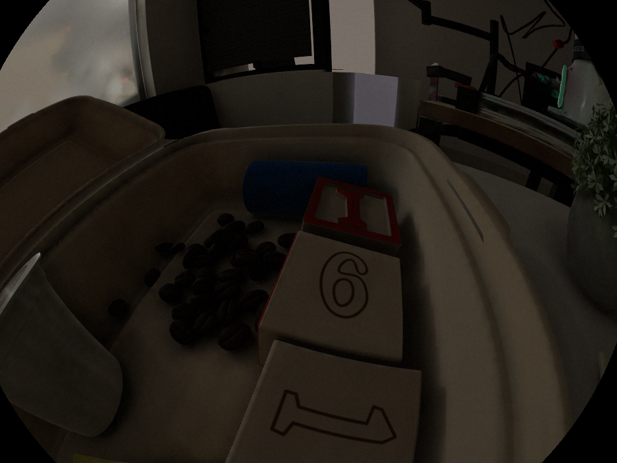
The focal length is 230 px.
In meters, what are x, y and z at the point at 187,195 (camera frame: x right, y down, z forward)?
(-0.076, -0.023, 0.131)

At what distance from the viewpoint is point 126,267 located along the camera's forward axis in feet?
0.280

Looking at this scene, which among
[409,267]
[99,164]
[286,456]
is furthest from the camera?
[99,164]

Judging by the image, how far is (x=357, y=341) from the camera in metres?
0.041

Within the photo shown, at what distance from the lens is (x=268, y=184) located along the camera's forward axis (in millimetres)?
108

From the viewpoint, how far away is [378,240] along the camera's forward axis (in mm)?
64

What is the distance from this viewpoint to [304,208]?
109mm

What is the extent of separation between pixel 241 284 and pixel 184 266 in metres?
0.028

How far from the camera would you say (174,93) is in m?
0.656

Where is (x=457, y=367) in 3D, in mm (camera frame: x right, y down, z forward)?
(31, 28, 35)

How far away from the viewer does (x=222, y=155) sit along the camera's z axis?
0.138m

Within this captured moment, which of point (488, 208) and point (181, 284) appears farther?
point (181, 284)

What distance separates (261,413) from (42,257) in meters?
0.108

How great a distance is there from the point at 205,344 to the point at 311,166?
0.288 feet

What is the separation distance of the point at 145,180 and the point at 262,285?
0.300 ft

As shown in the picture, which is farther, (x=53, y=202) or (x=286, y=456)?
(x=53, y=202)

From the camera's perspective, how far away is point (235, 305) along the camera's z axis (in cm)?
7.4
